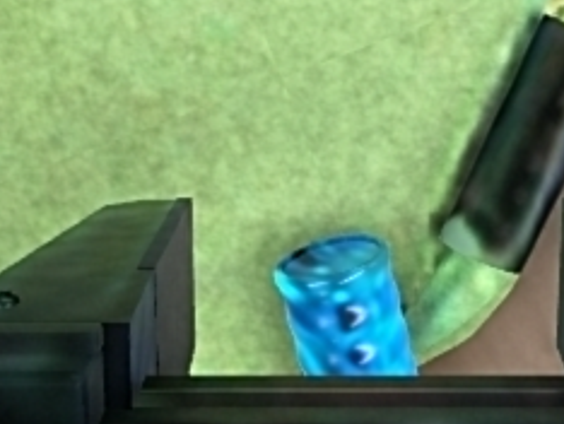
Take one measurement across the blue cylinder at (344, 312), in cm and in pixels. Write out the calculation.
Physical size: about 2.1 cm
Endpoints: (289, 325), (399, 300)
Size in the image = sqrt((399 - 289)^2 + (325 - 300)^2) = 113 px
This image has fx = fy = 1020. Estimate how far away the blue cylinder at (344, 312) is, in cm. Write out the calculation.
Depth = focal length * physical size / size in the image = 1020 * 2.1 / 113 = 19.0 cm
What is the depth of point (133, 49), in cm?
19.7
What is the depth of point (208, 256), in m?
0.205
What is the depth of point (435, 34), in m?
0.196
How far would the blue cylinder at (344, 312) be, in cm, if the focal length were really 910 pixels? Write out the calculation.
Depth = focal length * physical size / size in the image = 910 * 2.1 / 113 = 16.9 cm
